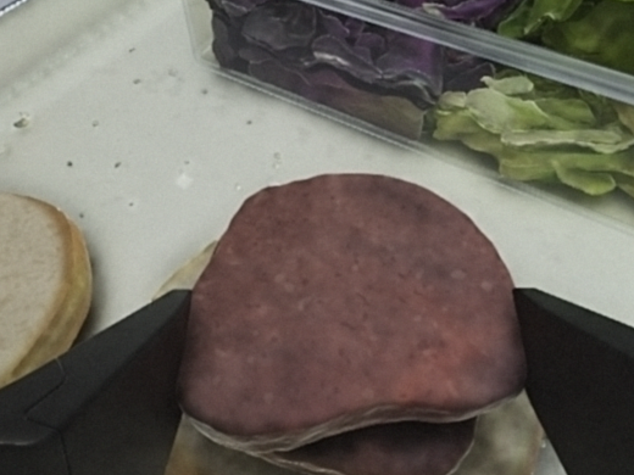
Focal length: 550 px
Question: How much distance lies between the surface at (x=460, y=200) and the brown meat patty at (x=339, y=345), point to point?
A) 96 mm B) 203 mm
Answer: A

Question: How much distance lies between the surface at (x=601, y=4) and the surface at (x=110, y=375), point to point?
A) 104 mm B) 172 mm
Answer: B

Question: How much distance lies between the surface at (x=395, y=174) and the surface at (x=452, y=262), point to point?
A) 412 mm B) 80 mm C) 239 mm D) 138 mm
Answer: B

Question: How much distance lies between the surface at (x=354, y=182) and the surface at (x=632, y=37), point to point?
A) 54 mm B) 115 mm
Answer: B

